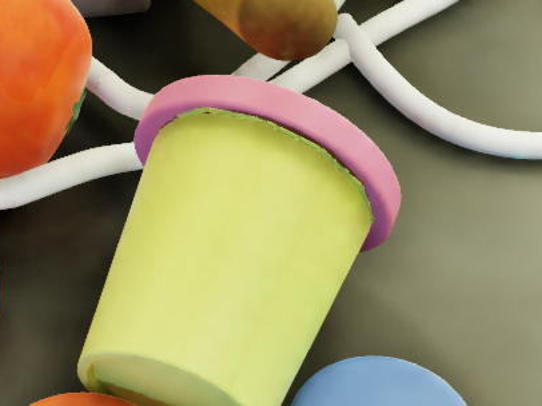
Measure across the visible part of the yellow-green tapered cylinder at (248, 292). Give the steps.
Physical span ≈ 4.0 cm
Endpoints: (124, 229), (318, 328)
Span in the image = √((318 − 124)² + (328 − 229)²) = 218 px
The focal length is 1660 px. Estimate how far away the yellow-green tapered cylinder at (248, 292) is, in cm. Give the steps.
Depth = focal length × physical span ÷ span in the image = 1660 × 4.0 ÷ 218 = 30.5 cm
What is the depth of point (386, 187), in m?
0.31
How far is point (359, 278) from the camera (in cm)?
34.3
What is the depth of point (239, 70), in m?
0.37
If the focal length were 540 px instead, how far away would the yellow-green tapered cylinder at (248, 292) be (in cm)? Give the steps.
Depth = focal length × physical span ÷ span in the image = 540 × 4.0 ÷ 218 = 9.9 cm
